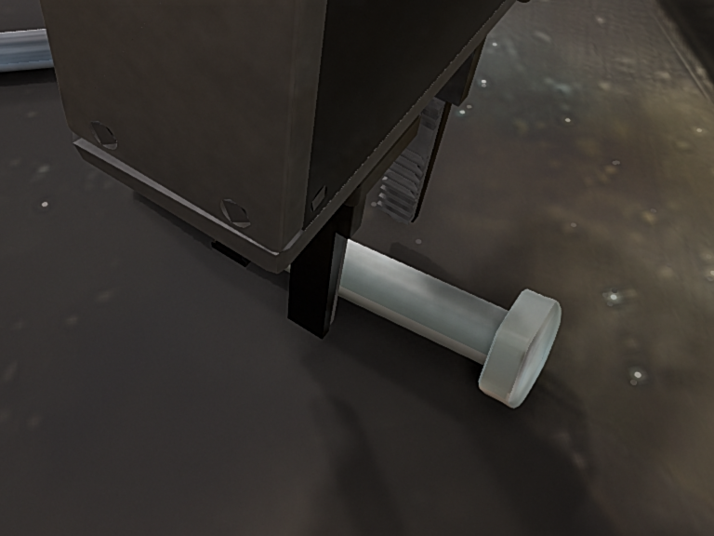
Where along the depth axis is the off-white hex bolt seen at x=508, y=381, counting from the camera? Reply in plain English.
The camera sees the off-white hex bolt seen at x=508, y=381 at a depth of 245 millimetres.

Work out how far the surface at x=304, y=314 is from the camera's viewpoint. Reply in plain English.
The surface at x=304, y=314 is at a depth of 254 millimetres.

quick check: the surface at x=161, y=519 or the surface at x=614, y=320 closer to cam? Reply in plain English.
Of the surface at x=161, y=519 and the surface at x=614, y=320, the lower depth value goes to the surface at x=161, y=519.

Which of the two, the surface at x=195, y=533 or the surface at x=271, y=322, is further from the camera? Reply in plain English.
As for the surface at x=195, y=533 and the surface at x=271, y=322, the farther away is the surface at x=271, y=322.

